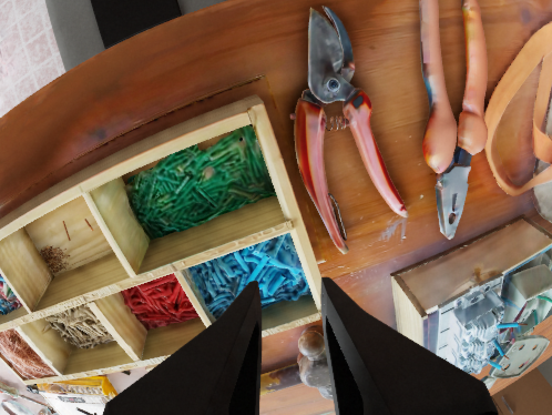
- Of pixel column 277, row 304 and the pruning shears @ column 324, row 82, which sits deeper in the scene?
A) pixel column 277, row 304
B) the pruning shears @ column 324, row 82
- A) pixel column 277, row 304
- Of pixel column 211, row 143 and pixel column 401, row 238, which sits deeper in the scene?
A) pixel column 401, row 238
B) pixel column 211, row 143
- A) pixel column 401, row 238
- Of the pliers @ column 471, row 143 and pixel column 46, row 108, which sits deeper in the scene?
A) the pliers @ column 471, row 143
B) pixel column 46, row 108
- A) the pliers @ column 471, row 143
